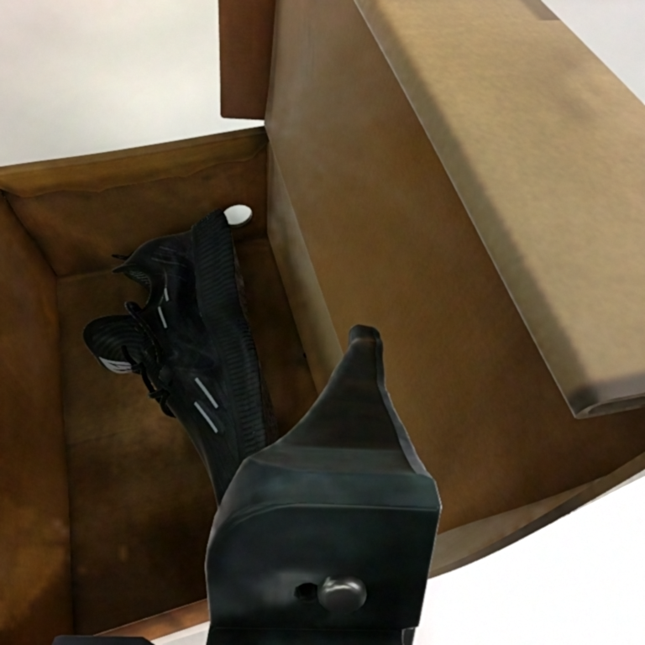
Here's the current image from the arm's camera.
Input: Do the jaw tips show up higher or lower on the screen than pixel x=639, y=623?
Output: higher
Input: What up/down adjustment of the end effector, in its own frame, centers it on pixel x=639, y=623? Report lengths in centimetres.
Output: 28.0 centimetres down
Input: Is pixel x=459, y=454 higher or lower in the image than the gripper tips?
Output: lower
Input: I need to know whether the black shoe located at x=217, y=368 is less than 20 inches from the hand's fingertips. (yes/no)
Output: yes
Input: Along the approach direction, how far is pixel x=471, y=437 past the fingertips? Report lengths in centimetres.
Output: 3.2 centimetres
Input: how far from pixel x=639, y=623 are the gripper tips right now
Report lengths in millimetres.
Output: 348 millimetres
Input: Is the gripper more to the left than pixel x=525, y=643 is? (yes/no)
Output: yes
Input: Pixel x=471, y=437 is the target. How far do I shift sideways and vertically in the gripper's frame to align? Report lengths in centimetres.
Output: 0.8 centimetres right; 5.1 centimetres down
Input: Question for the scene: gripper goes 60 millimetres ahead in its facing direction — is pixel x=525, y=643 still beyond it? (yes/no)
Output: yes
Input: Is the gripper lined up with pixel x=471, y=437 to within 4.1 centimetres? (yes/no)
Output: no
